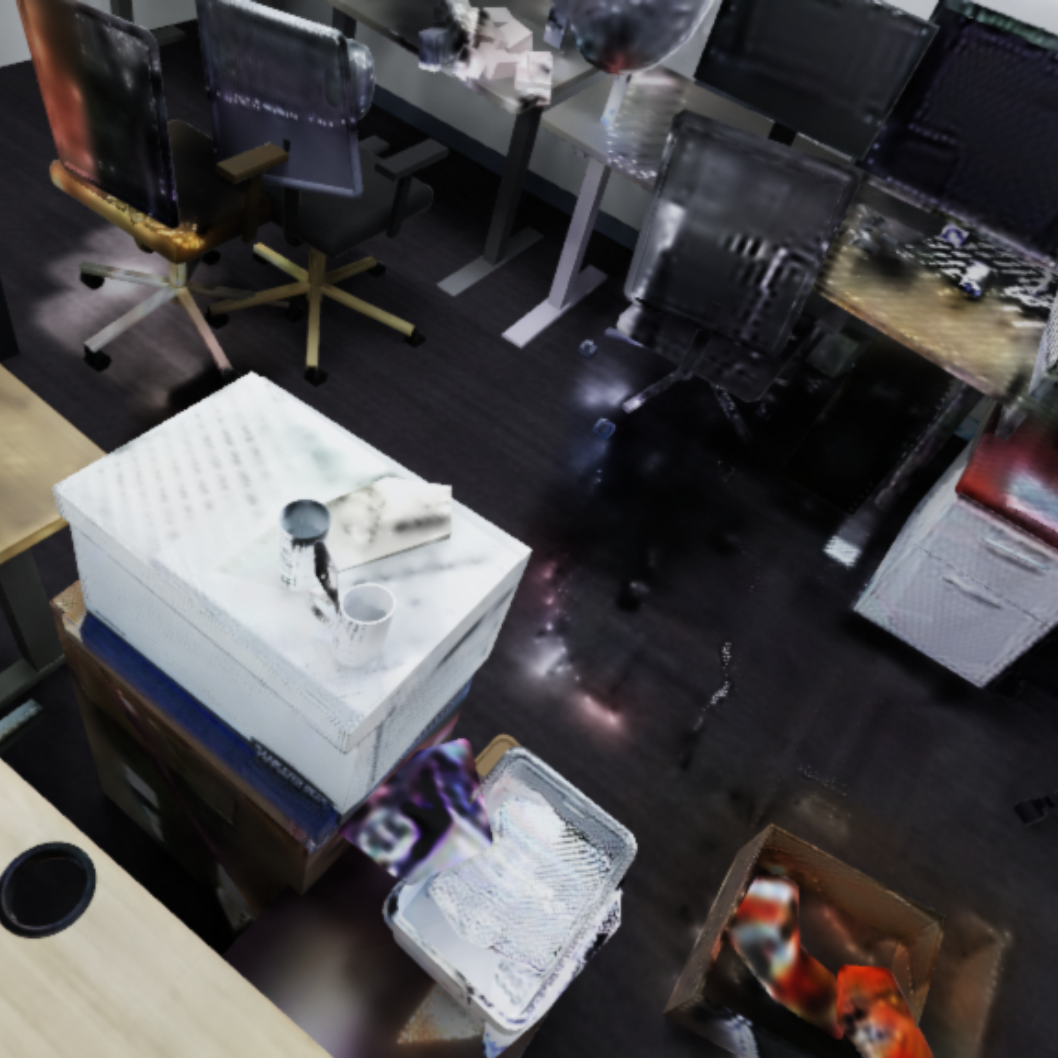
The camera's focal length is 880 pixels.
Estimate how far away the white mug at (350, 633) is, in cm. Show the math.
Actual size ~ 8.6 cm
Edges: (350, 590), (350, 666)
Size in pixels = 666 - 590 = 76 px
Depth = focal length * actual size / size in pixels = 880 * 8.6 / 76 = 99.6 cm
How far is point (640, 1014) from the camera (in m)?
1.714
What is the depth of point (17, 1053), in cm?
79.6
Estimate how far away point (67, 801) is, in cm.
177.2
